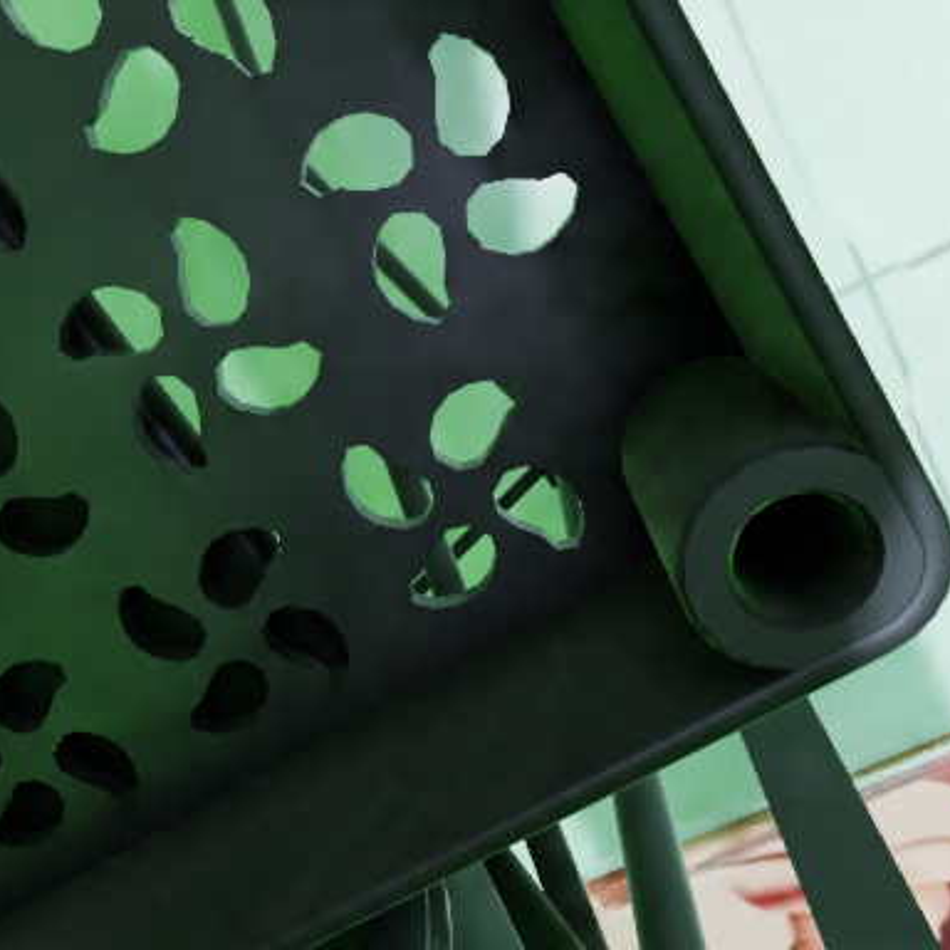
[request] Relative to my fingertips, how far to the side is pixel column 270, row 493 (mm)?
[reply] Left by 14 millimetres.
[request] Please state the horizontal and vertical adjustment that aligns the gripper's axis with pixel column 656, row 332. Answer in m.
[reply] Right by 0.018 metres and up by 0.051 metres.
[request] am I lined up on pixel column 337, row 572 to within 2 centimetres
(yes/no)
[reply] No.
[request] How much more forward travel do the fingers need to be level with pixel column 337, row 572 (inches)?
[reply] 0.4 inches.
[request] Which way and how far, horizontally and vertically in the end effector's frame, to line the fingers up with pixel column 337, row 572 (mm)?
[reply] Left by 8 millimetres and up by 29 millimetres.
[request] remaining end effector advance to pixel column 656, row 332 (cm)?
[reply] 1.1 centimetres.
